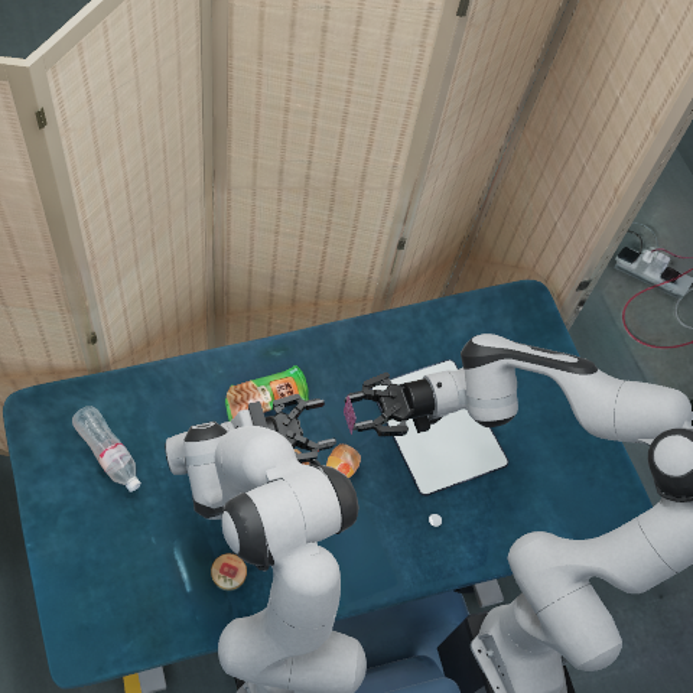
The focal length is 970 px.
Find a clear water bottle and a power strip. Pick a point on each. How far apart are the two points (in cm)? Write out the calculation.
Clear water bottle: at (107, 441), depth: about 218.9 cm
Power strip: at (650, 269), depth: about 336.6 cm
Gap across the image: about 179.2 cm
Depth gap = 336.6 - 218.9 = 117.7 cm
Straight-line distance = sqrt(gap across the image^2 + depth gap^2) = sqrt(179.2^2 + 117.7^2) = 214.4 cm
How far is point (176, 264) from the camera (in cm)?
246.0
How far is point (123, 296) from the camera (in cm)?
228.3
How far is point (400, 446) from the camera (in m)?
2.258
